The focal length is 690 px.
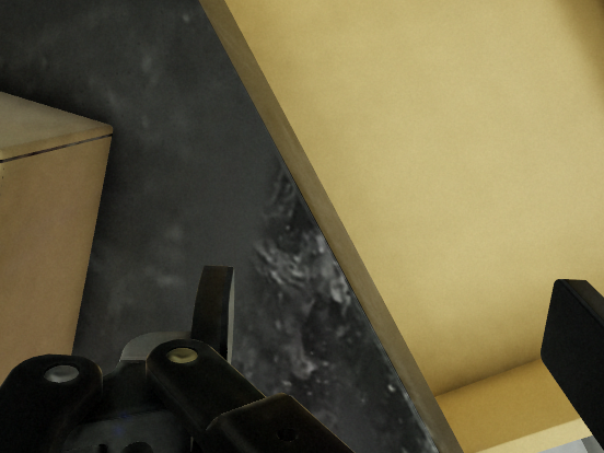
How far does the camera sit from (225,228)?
1.000ft

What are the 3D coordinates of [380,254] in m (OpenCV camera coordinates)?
(0.052, 0.019, 0.466)

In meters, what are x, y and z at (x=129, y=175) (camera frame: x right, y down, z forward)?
(-0.077, -0.023, 0.308)

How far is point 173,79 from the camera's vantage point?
292mm

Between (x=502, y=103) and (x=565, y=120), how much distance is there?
0.038 meters

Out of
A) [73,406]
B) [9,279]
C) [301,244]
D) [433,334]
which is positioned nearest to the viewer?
[73,406]

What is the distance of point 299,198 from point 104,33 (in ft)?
0.360

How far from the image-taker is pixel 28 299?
10.97 inches

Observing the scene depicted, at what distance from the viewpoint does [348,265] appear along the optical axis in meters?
0.311

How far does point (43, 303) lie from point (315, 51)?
0.238 m

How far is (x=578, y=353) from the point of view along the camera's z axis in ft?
0.489

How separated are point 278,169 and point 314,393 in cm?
10.4

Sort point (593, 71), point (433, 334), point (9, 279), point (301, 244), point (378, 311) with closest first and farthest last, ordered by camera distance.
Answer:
point (9, 279) < point (301, 244) < point (378, 311) < point (593, 71) < point (433, 334)

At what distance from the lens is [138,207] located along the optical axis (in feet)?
1.020

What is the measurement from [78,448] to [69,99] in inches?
9.03

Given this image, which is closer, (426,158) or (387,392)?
(387,392)

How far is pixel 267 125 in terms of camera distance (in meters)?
0.293

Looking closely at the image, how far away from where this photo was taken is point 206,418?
0.097 m

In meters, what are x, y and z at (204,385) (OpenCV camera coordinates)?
(-0.015, 0.024, 0.105)

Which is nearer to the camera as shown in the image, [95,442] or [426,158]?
[95,442]

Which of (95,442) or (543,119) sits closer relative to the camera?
(95,442)

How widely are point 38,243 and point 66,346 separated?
75 mm

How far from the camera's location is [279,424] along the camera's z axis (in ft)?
0.299
